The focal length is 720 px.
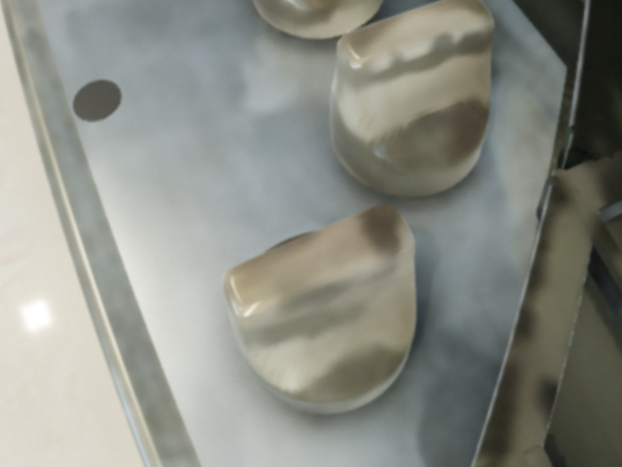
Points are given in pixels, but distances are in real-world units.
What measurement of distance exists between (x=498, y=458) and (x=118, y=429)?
9.8cm

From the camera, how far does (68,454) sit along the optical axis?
170 millimetres

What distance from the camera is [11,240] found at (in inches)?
7.81

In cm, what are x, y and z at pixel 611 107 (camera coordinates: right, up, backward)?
(6.9, 2.9, -15.3)

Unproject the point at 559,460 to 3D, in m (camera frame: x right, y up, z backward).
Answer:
(0.061, -0.055, -0.162)

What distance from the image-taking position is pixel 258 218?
0.195 meters

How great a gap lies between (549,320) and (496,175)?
0.239ft

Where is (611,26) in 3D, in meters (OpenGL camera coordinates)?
(0.075, 0.052, -0.163)

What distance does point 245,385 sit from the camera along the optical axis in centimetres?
17.5

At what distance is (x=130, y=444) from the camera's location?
17.1 centimetres

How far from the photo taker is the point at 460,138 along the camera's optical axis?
0.180 metres

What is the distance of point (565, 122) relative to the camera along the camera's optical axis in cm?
20.4

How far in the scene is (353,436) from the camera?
0.168 m

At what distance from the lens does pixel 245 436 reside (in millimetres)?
169

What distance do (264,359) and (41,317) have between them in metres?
0.075
